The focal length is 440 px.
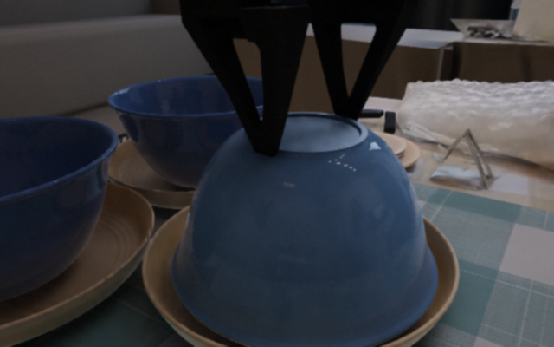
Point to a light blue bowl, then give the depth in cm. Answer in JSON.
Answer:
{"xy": [326, 247], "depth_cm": 21.0}

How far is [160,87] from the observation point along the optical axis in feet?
1.564

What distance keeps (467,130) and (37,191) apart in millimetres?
585

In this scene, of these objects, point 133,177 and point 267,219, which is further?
point 133,177

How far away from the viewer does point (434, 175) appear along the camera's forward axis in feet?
2.188

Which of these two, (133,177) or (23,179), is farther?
(133,177)

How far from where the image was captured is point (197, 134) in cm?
35.8

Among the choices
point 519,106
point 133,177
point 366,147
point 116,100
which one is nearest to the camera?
point 366,147

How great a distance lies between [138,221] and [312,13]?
0.207 m

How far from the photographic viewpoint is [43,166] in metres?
0.348

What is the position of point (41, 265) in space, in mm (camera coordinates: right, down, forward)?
(-137, 53, 254)

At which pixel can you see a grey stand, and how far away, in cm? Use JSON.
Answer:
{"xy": [473, 174], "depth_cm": 66.7}

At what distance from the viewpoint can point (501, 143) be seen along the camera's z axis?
0.733 m

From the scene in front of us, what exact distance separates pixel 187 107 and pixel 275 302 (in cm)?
32.7

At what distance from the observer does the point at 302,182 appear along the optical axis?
214 millimetres

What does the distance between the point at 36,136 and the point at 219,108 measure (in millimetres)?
202

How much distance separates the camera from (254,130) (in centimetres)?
22.3

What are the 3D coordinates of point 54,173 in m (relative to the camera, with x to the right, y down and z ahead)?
(-0.176, 0.000, 0.348)

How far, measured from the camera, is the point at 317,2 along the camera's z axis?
26.9 cm
